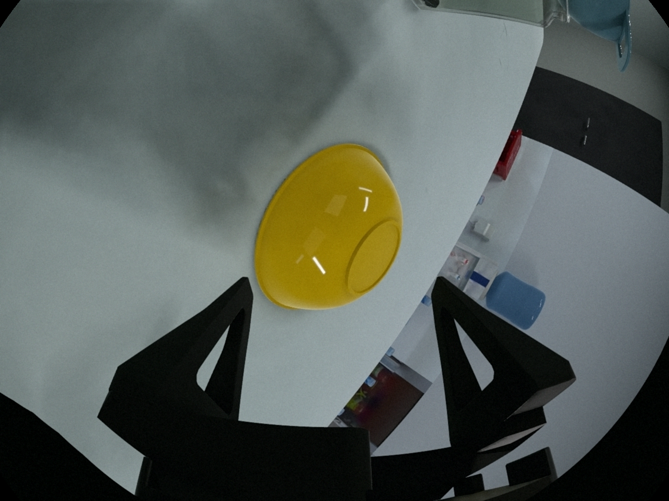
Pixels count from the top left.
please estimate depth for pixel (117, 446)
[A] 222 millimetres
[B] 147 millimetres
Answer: B
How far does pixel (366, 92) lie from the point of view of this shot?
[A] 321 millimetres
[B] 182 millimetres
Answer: B
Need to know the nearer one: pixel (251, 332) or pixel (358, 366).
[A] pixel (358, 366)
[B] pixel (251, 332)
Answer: B
